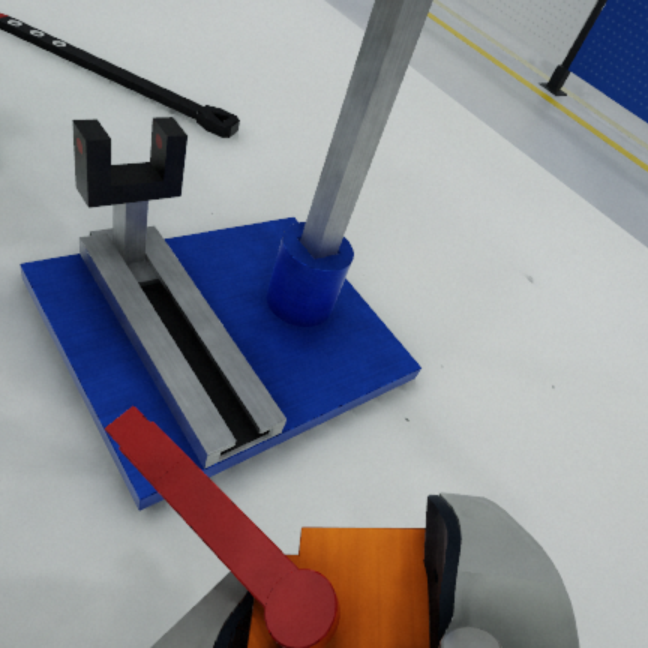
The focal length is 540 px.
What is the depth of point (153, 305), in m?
0.25
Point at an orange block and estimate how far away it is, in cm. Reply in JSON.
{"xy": [317, 585], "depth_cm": 9.1}
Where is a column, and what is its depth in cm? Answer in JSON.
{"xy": [329, 215], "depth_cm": 24.1}
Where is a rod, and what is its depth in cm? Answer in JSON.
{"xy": [210, 120], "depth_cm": 38.5}
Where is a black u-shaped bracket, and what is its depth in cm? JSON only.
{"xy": [95, 161], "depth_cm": 21.1}
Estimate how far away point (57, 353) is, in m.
0.24
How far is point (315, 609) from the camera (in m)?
0.09
